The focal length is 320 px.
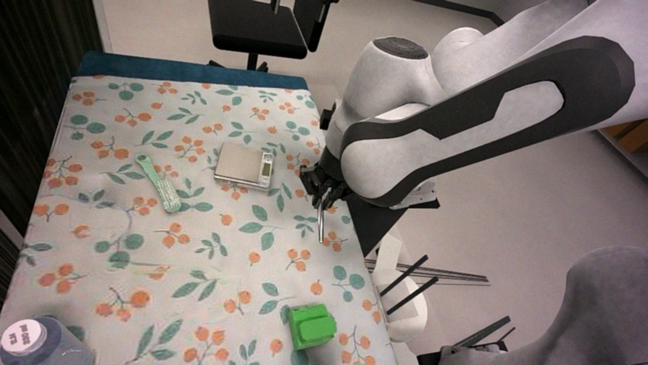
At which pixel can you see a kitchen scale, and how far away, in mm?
(233, 166), 721 mm

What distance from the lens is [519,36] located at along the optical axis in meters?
0.498

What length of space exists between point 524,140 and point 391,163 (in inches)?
4.40

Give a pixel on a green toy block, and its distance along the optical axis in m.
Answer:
[307, 329], 0.513 m

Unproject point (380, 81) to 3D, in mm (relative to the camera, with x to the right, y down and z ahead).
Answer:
(67, -120, 384)

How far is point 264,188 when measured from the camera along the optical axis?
0.722m

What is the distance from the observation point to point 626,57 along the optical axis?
20.2cm

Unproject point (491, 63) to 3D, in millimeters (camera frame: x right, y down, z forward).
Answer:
(264, -188, 508)

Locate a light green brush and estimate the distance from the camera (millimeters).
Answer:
(170,203), 616 millimeters

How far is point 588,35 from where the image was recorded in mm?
212

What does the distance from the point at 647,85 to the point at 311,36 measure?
5.140 feet

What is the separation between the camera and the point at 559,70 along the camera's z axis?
21.6 cm

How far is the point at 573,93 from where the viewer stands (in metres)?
0.215

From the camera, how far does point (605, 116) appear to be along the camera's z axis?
0.709ft

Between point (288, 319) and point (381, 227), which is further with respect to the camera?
point (381, 227)

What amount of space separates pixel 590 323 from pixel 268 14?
5.969ft

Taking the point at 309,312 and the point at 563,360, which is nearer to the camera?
the point at 563,360

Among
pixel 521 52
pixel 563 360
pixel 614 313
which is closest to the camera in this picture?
pixel 614 313

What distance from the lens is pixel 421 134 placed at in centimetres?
28.8

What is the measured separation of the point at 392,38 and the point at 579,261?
13.68 inches
